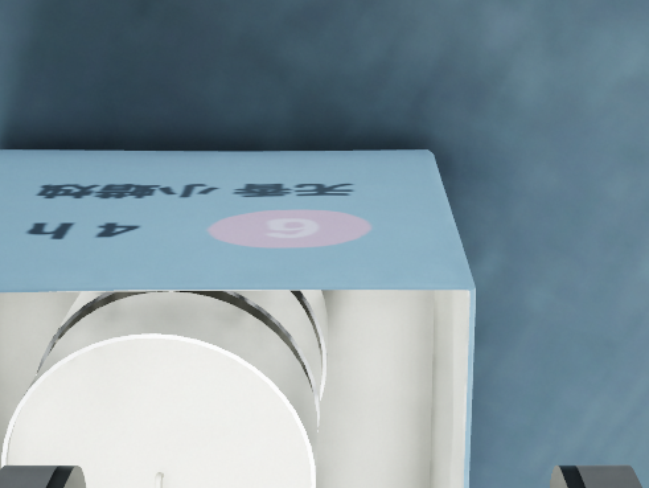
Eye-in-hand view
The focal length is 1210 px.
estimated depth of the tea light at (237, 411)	145mm.
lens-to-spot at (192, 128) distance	203mm.
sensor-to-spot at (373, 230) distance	156mm.
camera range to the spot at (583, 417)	218mm.
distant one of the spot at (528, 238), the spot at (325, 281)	The spot at (528, 238).
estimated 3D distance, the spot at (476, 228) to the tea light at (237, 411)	76mm.
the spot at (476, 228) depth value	207mm.
